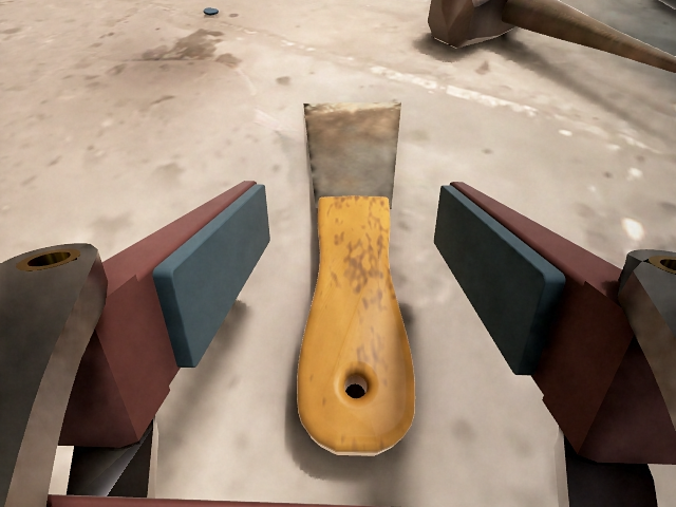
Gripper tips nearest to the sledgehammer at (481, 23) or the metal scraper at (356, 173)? metal scraper
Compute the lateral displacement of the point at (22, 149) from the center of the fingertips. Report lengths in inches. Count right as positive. -7.5
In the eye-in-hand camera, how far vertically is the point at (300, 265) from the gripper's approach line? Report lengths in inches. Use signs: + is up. -1.2
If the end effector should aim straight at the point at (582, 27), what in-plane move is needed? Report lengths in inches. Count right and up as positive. 5.4, 2.9
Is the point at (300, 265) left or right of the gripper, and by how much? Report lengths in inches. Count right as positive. -0.8
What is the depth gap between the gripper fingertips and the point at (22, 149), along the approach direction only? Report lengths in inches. 3.3
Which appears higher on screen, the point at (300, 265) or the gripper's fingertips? The gripper's fingertips
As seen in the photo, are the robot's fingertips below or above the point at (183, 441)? Above
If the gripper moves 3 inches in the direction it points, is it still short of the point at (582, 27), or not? Yes
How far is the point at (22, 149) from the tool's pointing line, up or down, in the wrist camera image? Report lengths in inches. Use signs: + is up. 0.4
